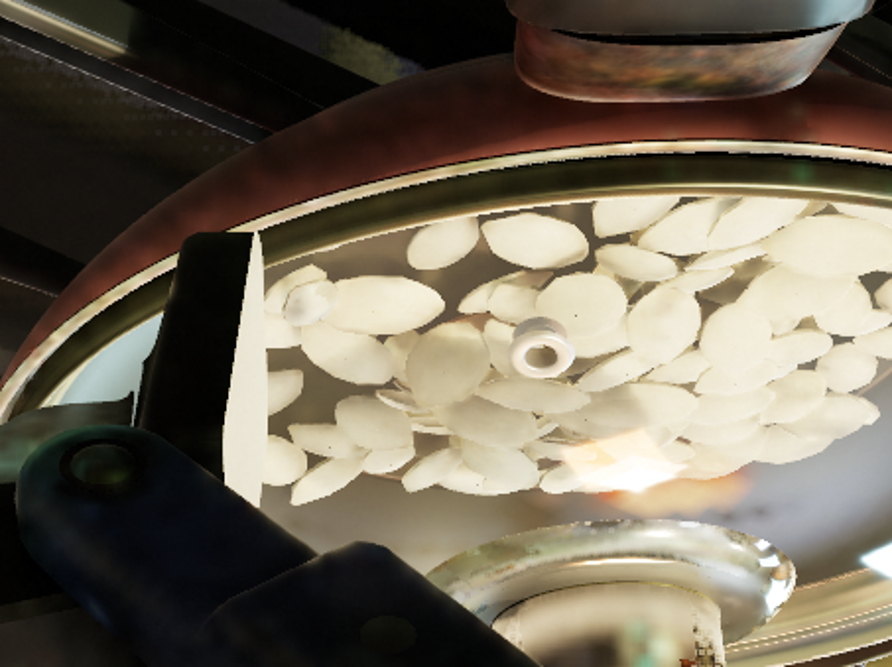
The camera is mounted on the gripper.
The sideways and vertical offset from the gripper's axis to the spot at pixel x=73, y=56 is 83 millimetres to the left and 20 millimetres down.
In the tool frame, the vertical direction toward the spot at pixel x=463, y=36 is down.
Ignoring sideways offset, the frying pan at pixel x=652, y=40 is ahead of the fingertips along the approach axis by 30 millimetres.
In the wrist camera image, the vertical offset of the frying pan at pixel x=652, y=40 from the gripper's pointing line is 15 millimetres up.
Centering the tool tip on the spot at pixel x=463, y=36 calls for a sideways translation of 13 millimetres to the left.
